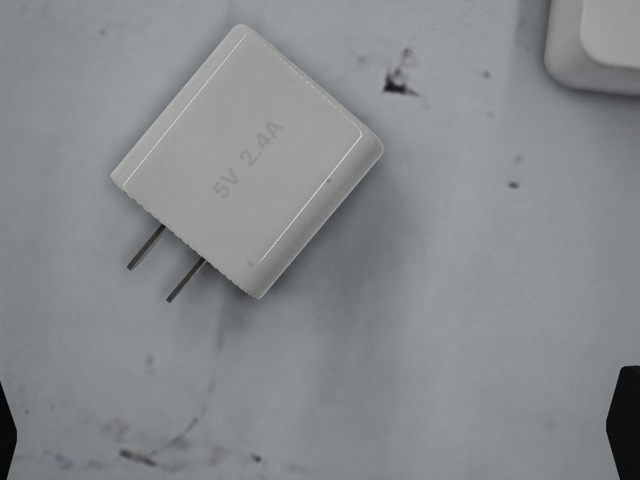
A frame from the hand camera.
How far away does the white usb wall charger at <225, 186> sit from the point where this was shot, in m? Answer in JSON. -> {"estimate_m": 0.160}
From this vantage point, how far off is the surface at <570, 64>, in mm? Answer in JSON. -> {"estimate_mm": 173}
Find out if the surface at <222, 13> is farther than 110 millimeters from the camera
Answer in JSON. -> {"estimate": true}
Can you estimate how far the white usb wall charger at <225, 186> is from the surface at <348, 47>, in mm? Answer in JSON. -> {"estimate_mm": 58}
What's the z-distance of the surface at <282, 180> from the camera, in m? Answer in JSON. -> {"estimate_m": 0.161}
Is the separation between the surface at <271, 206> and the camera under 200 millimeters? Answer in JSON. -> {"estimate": true}
